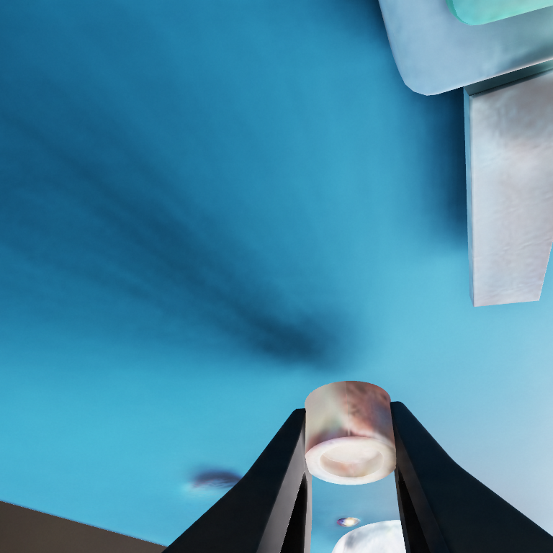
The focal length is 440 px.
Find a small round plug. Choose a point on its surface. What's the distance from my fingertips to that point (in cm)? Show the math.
Where the fingertips would meet: at (349, 424), depth ≈ 11.3 cm
Small round plug: at (333, 433), depth ≈ 9.7 cm
Ahead = object depth − fingertip depth = 9.7 − 11.3 = -1.6 cm
Right of the fingertips ≈ -0.4 cm
Down from the fingertips ≈ -0.3 cm
Total distance = √(ahead² + right² + down²) = √((-1.6)² + (-0.4)² + (-0.3)²) = 1.7 cm
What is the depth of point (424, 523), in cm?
7.1
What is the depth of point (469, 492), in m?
0.07
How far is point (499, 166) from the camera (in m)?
0.07
